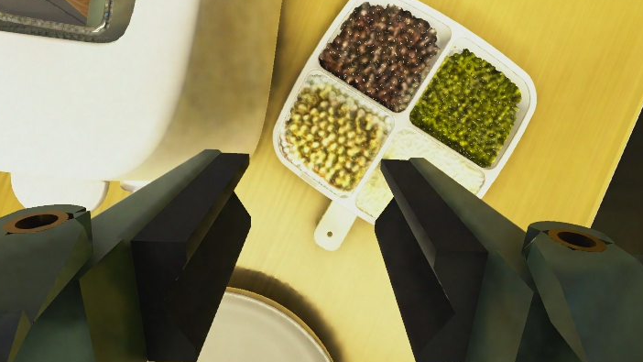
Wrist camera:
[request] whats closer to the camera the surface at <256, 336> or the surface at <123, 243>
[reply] The surface at <123, 243>.
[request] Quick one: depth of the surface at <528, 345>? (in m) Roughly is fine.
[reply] About 0.04m.
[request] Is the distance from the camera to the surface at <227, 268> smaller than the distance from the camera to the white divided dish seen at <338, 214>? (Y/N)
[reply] Y.
